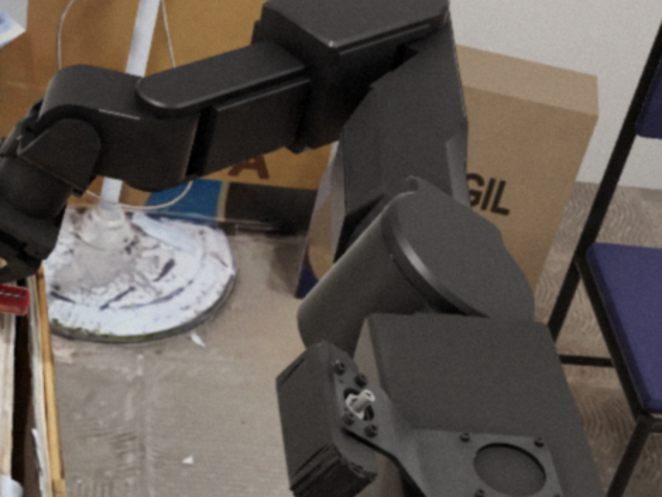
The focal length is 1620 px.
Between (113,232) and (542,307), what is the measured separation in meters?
0.828

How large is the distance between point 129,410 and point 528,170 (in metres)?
0.776

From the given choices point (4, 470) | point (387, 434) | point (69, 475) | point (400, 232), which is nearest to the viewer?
point (387, 434)

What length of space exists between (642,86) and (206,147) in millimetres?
1208

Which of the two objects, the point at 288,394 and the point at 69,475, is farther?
the point at 69,475

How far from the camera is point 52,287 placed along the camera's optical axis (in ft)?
9.131

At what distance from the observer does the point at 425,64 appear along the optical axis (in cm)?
127.5

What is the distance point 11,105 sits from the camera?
2796 millimetres

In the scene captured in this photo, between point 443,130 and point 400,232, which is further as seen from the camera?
point 443,130

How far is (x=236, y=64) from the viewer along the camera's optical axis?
1.218 meters

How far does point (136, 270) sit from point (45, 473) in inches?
65.36

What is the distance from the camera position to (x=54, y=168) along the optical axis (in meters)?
1.164

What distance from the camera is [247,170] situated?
294.0 cm

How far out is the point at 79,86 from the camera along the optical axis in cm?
116.2

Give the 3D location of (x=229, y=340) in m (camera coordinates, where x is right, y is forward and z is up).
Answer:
(-0.177, 2.820, -0.161)

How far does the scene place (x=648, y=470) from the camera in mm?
2780

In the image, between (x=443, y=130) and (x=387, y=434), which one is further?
(x=443, y=130)

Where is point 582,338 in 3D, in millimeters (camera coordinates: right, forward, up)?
(465, 3032, -167)

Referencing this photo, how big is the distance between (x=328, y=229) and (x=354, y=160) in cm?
169.2

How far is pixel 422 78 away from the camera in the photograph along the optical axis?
4.114 feet

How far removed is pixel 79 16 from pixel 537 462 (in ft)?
6.433

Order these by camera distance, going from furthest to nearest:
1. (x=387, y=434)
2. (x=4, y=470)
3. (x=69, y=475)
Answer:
(x=69, y=475) > (x=4, y=470) > (x=387, y=434)

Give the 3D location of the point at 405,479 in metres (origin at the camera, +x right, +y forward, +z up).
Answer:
(0.038, 0.832, -0.118)
